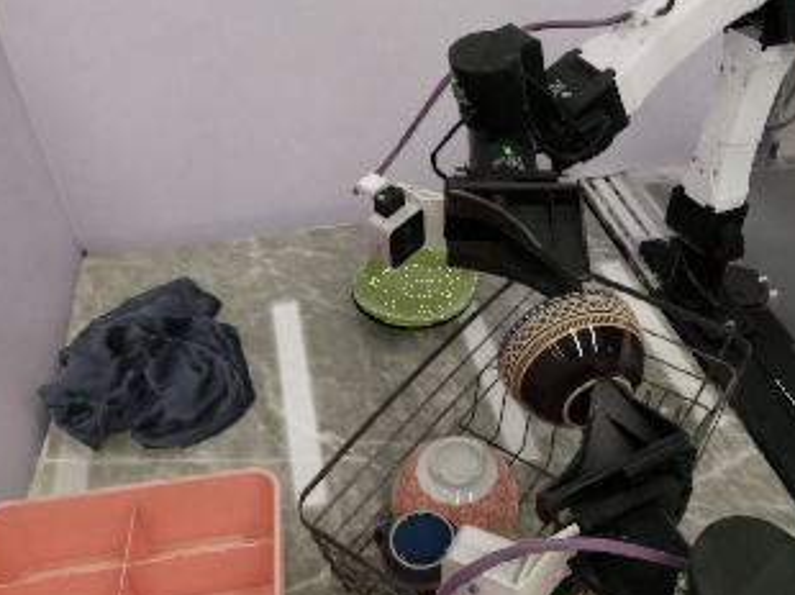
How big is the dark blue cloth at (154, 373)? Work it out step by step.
Physical size ≈ 20.9 cm
Endpoints: (51, 415), (240, 339)
Size in the image = √((240 - 51)² + (415 - 339)²) = 204 px
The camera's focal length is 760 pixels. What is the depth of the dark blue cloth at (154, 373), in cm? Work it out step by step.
Distance = focal length × physical size / size in the image = 760 × 20.9 / 204 = 77.9 cm
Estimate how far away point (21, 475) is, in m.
0.71
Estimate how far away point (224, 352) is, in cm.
84.8
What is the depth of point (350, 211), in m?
1.12
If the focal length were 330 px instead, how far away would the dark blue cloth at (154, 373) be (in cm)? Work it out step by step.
Distance = focal length × physical size / size in the image = 330 × 20.9 / 204 = 33.8 cm
